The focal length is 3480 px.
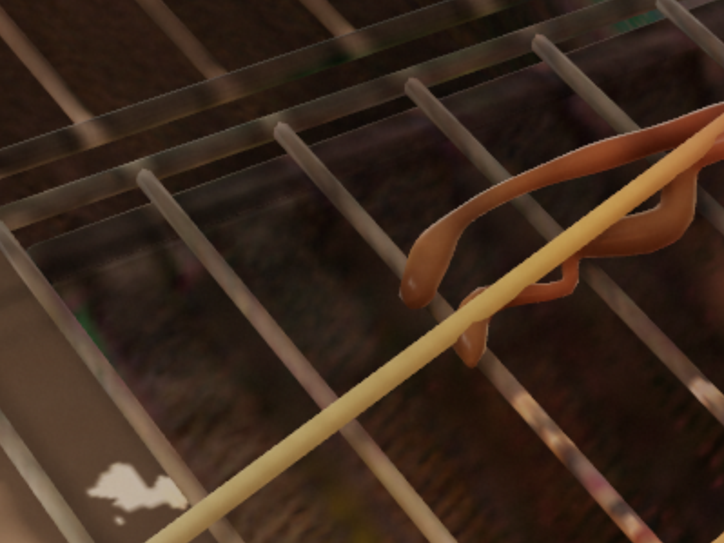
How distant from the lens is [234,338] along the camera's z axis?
50.5cm

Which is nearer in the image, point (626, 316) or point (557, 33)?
point (626, 316)

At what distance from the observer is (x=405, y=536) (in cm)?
54.7

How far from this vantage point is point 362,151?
1.649 feet

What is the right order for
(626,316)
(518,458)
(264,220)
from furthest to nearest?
(518,458)
(264,220)
(626,316)

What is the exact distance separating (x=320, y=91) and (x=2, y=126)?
0.240ft

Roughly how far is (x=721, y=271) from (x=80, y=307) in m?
0.12

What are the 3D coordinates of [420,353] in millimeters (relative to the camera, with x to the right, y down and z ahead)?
(7, 10, 438)

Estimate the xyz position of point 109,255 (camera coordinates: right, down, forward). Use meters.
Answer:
(-0.035, -0.002, 0.486)

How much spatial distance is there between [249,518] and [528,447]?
50 millimetres

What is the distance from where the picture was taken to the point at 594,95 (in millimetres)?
491

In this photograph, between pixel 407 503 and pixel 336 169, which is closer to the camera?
pixel 407 503

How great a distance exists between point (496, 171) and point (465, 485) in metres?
0.09

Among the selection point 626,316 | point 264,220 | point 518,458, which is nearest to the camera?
point 626,316

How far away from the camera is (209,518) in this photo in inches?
16.44

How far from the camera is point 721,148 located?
470mm

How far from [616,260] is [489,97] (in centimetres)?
4.0

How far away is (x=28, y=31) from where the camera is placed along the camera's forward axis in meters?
0.83

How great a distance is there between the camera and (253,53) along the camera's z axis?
0.81m

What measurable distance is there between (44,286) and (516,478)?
4.64 inches

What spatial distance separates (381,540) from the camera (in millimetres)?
545

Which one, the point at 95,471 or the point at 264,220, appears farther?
the point at 264,220

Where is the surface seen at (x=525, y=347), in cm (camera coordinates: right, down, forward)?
(2.5, 1.2, 53.7)
